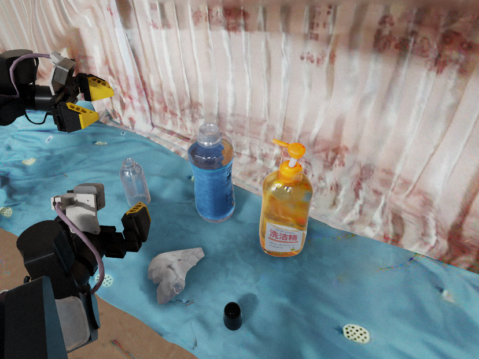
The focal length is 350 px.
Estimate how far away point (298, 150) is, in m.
0.53
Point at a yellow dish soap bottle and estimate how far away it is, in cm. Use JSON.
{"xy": [285, 221], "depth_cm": 60.8}
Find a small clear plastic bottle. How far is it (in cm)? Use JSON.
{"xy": [129, 182], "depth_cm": 74.9}
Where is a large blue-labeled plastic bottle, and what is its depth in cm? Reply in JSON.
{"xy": [218, 189], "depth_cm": 69.2}
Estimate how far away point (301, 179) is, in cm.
56.6
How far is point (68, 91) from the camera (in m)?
0.76
